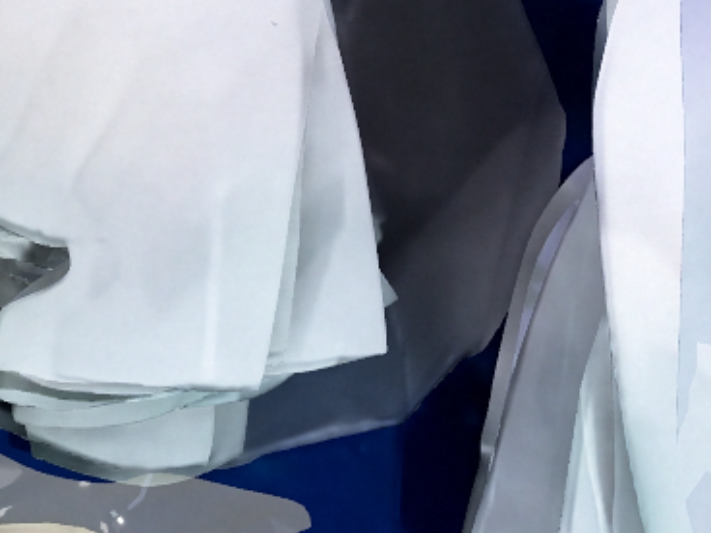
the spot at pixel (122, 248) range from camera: 30.5 in.
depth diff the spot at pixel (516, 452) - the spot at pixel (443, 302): -6.2 in.
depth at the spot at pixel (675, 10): 29.8 in.
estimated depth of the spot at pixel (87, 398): 30.0 in.
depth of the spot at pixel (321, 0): 33.3 in.
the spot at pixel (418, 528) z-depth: 35.4 in.
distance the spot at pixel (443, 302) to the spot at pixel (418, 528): 5.9 in.
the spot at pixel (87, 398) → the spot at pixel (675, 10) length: 12.7 in.
